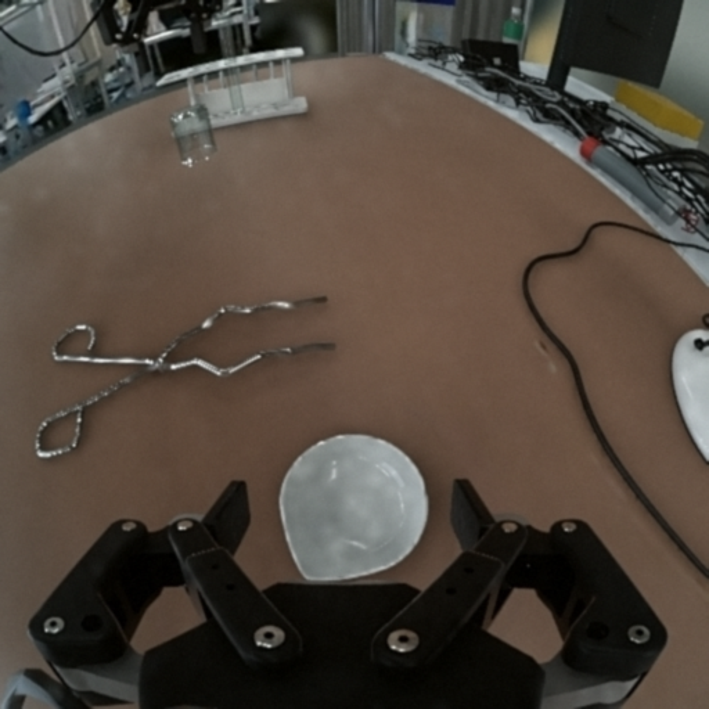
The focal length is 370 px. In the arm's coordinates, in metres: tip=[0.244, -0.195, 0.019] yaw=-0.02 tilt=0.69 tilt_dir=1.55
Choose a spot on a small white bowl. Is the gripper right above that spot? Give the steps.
Small white bowl: at (356, 492)
Going straight down, the gripper lands at: (351, 499)
Gap right in the picture ≈ 0.003 m
Gap up in the picture ≈ 0.004 m
Picture right, in the arm's axes = (cos(yaw), sin(yaw)) = (cos(-0.02), sin(-0.02)) = (1.000, -0.020)
Picture up, in the arm's axes = (-sin(yaw), cos(yaw)) = (0.020, 1.000)
Move = gap right · picture right + gap up · picture up = 0.003 · (1.000, -0.020) + 0.004 · (0.020, 1.000) = (0.003, 0.004) m
Goal = tip + move = (0.244, -0.195) + (0.003, 0.004) = (0.247, -0.191) m
Length of the move = √(0.003² + 0.004²) = 0.005 m
Lined up (within 0.02 m)? 0.005 < 0.02, so yes
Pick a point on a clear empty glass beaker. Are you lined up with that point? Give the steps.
Clear empty glass beaker: at (189, 130)
Going straight down, the gripper lands at: (351, 499)
Gap right in the picture ≈ -0.197 m
Gap up in the picture ≈ 0.385 m
Picture right, in the arm's axes = (cos(yaw), sin(yaw)) = (cos(-0.02), sin(-0.02)) = (1.000, -0.020)
Picture up, in the arm's axes = (-sin(yaw), cos(yaw)) = (0.020, 1.000)
Move = gap right · picture right + gap up · picture up = -0.197 · (1.000, -0.020) + 0.385 · (0.020, 1.000) = (-0.189, 0.389) m
Goal = tip + move = (0.244, -0.195) + (-0.189, 0.389) = (0.055, 0.194) m
Length of the move = √((-0.189)² + 0.389²) = 0.432 m
Lined up (within 0.02 m)? 0.432 ≥ 0.02, so no
